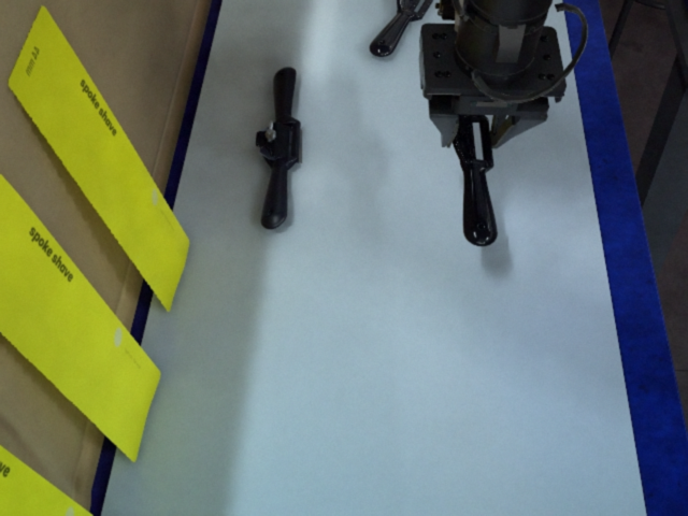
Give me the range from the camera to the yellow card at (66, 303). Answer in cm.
51.7 cm.
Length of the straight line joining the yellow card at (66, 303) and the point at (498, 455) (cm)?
31.8 cm.
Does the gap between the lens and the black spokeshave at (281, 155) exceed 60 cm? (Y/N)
Y.
